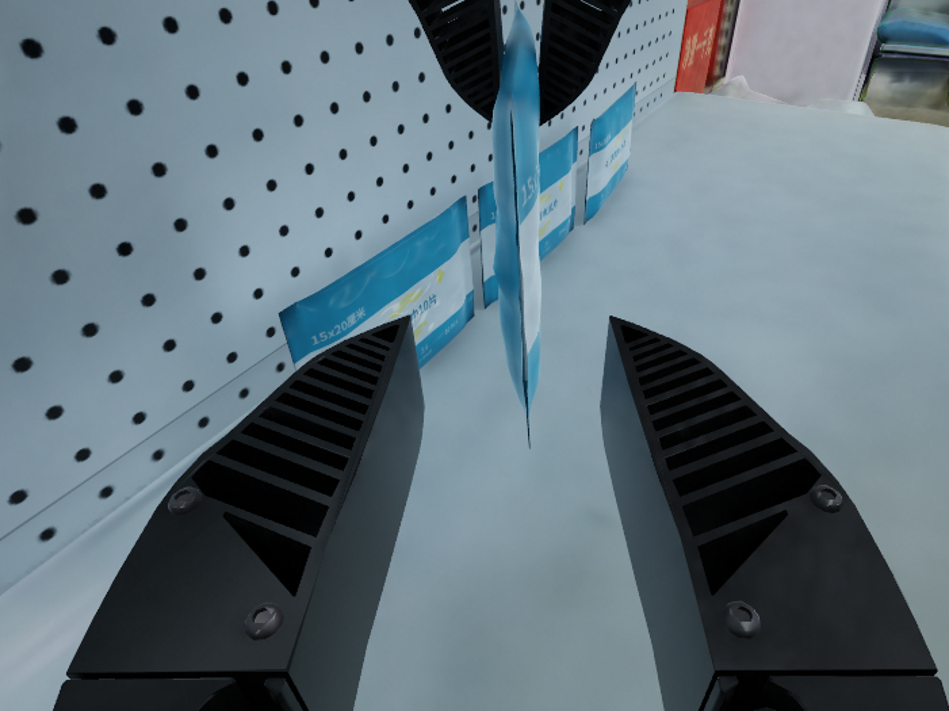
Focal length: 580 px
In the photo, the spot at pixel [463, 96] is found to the left of the gripper.
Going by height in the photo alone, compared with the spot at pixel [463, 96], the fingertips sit lower.
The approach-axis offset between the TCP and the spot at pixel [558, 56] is 9 cm.
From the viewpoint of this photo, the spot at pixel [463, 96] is 16 cm away.
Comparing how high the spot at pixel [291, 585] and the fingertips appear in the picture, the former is lower.
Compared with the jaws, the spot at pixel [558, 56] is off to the right.
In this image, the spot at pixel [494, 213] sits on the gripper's left.
